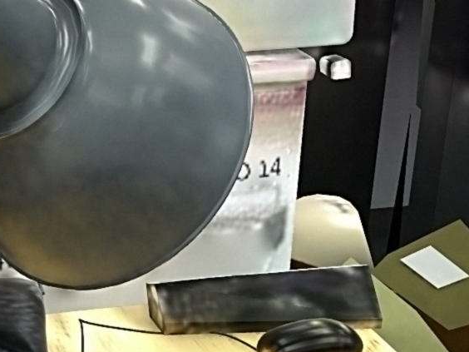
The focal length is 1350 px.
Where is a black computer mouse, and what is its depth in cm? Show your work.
Location: (326, 350)
Opposite edges: (256, 347), (362, 340)
Size in pixels = sqrt((362 - 256)^2 + (347 - 340)^2) = 106 px
Actual size ≈ 10.7 cm
Depth = focal length * actual size / size in pixels = 1350 * 10.7 / 106 = 136.3 cm
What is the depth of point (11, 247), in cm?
61.6
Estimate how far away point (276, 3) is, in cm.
152.3
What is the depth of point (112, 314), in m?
1.400
